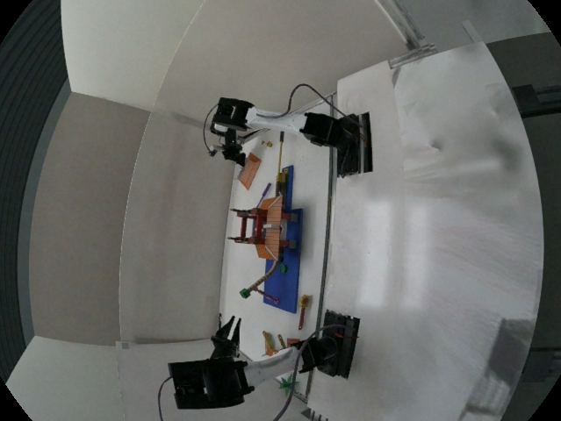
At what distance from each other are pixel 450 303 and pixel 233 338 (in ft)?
1.840

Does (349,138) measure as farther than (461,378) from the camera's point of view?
Yes

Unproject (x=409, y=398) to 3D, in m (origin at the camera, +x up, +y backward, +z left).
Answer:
(-0.468, -0.350, -0.321)

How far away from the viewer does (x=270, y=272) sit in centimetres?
77.4

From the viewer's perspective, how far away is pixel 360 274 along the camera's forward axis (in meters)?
0.563

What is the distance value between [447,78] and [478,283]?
523 mm

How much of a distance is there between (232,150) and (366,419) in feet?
3.784

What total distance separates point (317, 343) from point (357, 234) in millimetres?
317

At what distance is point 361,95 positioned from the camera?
64.9cm

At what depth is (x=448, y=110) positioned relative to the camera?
0.419 meters

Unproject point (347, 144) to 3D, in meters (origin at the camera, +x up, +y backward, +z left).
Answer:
(0.192, -0.610, -0.193)

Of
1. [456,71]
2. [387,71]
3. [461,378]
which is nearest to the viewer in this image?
[461,378]

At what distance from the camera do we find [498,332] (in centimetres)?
25.2

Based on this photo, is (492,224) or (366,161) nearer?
(492,224)

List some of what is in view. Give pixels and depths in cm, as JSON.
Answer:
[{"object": "green block", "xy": [246, 291], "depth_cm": 69.5}, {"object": "pole", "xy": [281, 177], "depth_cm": 84.7}, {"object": "roof", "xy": [246, 173], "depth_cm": 110.8}]

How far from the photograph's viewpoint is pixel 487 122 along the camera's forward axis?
0.335m

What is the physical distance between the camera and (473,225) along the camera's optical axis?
0.355m

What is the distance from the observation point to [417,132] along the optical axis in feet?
1.603
